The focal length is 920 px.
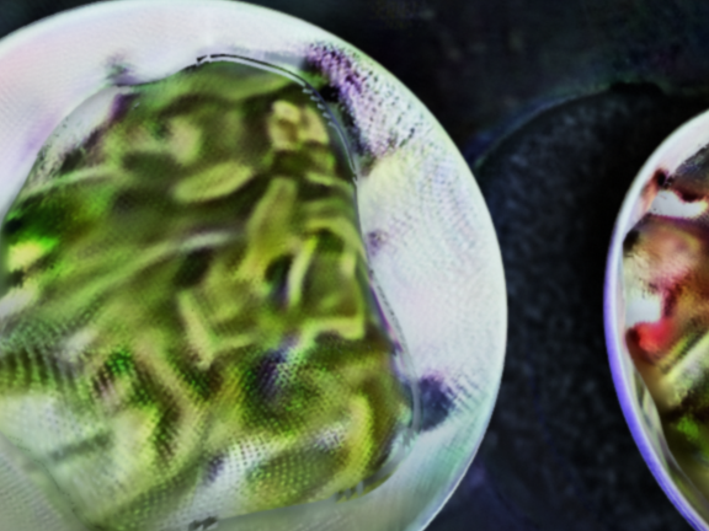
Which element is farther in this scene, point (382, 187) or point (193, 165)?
point (382, 187)

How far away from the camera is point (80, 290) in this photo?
24.5 cm

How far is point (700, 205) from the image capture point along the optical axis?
11.78 inches

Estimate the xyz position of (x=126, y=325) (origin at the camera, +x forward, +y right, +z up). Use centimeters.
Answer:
(24.5, -6.0, -1.6)

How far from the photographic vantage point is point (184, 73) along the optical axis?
0.275 m

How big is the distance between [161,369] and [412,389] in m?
0.074

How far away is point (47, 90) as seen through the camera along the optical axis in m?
0.263

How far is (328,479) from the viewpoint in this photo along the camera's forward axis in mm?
257

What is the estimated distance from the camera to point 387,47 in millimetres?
321

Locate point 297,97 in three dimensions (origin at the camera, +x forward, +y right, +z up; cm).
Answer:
(27.9, -1.7, 5.1)

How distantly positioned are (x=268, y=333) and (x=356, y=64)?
0.282 feet

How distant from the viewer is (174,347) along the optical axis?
0.248 metres

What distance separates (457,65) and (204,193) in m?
0.116

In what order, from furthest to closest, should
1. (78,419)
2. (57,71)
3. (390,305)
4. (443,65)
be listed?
(443,65) → (390,305) → (57,71) → (78,419)

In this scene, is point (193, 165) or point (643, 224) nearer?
point (193, 165)

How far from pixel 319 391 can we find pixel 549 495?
9.3 cm

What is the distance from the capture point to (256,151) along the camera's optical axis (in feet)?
0.871

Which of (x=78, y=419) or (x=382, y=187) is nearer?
(x=78, y=419)

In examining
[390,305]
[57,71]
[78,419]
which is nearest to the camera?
[78,419]

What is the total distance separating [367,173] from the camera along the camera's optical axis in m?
0.287

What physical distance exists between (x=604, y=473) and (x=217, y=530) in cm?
13.1

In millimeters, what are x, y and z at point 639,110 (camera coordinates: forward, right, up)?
(342, 107, 59)

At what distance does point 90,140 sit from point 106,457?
87 mm
